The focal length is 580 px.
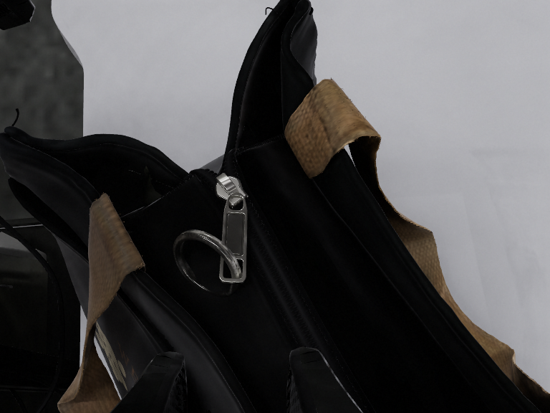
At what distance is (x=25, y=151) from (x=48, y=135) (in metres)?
1.095

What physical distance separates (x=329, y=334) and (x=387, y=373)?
0.020m

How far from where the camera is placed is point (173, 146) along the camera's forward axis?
1.262 ft

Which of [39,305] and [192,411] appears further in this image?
[39,305]

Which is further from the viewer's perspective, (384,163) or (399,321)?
(384,163)

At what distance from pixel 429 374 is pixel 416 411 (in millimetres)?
17

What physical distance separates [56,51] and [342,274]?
48.67 inches

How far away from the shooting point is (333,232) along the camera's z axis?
19.4 cm

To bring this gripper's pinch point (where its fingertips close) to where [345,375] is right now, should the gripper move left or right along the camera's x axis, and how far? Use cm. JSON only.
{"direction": "right", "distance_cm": 2.8}

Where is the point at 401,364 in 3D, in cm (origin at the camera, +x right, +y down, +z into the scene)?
(3.8, 4.7, 17.3)

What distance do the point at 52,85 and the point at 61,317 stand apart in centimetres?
92.4

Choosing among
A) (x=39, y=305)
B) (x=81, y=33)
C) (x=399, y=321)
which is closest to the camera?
(x=399, y=321)

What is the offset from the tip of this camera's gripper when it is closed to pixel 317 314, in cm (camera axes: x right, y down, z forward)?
(2.0, -0.5, 5.3)

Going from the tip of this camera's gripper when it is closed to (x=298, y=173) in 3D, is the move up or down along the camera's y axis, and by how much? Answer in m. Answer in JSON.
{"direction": "up", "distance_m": 0.049}

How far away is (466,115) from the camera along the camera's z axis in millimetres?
401

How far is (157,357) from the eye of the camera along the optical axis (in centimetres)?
11.1

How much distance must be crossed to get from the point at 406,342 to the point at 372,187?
0.293ft

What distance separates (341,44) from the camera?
41.5 cm

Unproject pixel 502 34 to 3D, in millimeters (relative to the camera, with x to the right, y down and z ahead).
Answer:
(167, -126, 423)

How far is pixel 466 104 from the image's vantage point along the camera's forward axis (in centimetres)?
40.3

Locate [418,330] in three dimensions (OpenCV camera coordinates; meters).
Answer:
(0.047, 0.041, 0.189)

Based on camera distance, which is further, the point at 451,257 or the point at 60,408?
the point at 451,257

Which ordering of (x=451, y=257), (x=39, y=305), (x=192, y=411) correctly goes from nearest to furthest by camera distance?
(x=192, y=411) < (x=451, y=257) < (x=39, y=305)

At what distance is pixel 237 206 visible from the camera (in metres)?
0.180

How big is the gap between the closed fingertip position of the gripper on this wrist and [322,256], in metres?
0.068

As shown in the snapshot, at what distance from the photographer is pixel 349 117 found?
192 mm

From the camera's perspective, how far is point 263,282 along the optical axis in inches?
6.86
